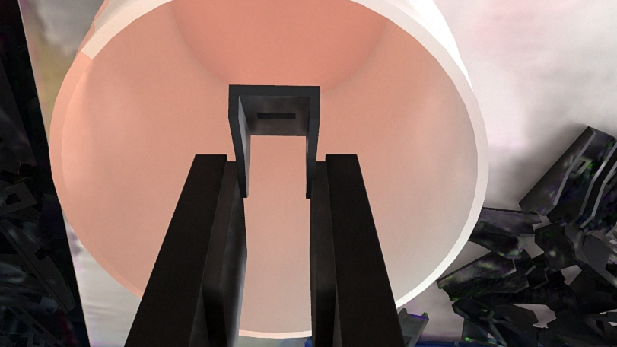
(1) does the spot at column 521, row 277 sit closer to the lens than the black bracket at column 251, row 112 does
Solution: No.
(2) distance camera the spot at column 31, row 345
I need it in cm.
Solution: 44 cm.
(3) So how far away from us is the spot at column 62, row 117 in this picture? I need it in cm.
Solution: 9 cm.
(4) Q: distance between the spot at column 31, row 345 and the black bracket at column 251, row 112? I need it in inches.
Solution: 17 in.
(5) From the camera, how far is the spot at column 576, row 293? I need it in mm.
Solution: 269 mm.
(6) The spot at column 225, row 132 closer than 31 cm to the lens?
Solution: Yes.
